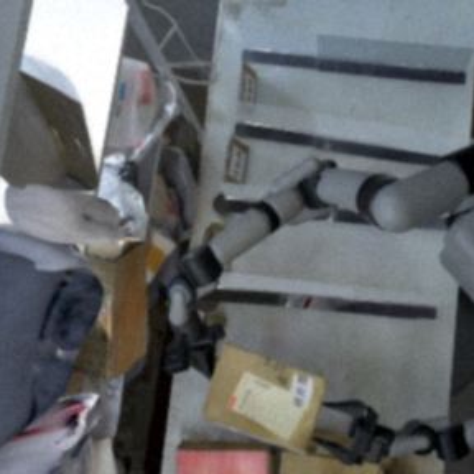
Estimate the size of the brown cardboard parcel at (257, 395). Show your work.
Physical span ≈ 21.0 cm
Endpoints: (210, 380), (319, 416)
Span in the image = √((319 - 210)² + (416 - 380)²) = 115 px
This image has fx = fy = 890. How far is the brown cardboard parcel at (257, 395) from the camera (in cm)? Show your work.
Distance = focal length · physical span / span in the image = 890 · 21.0 / 115 = 162.5 cm
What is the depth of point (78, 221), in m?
1.375
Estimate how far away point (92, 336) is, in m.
1.611
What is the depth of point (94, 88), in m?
1.497
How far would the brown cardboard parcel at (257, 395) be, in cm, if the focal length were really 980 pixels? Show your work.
Distance = focal length · physical span / span in the image = 980 · 21.0 / 115 = 179.0 cm
